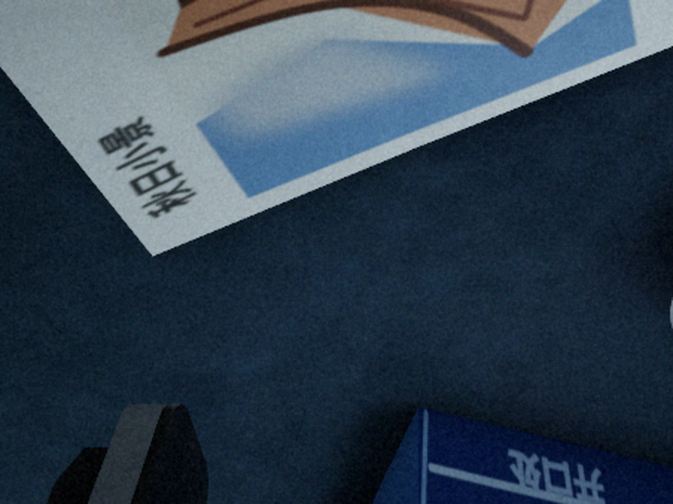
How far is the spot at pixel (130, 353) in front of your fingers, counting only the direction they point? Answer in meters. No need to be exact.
0.08

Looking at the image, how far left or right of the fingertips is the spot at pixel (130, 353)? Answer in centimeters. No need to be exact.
left by 9

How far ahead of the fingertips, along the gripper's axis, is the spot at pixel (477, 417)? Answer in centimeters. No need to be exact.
8

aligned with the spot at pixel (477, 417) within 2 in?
No

